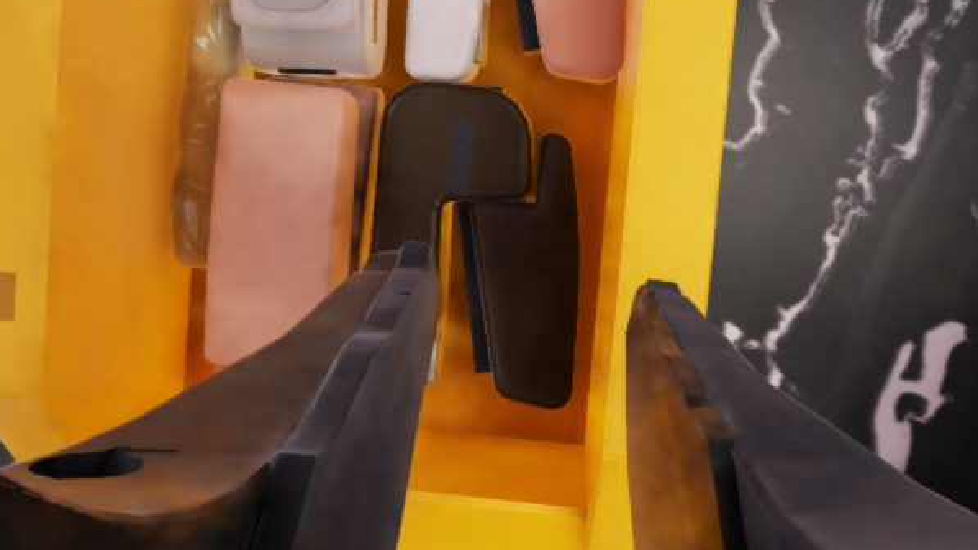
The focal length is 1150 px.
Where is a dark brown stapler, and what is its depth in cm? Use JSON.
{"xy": [418, 135], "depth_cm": 23.1}
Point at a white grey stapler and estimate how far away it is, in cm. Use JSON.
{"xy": [313, 0], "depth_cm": 21.4}
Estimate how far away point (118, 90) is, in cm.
21.2
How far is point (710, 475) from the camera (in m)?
0.09
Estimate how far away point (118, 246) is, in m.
0.22
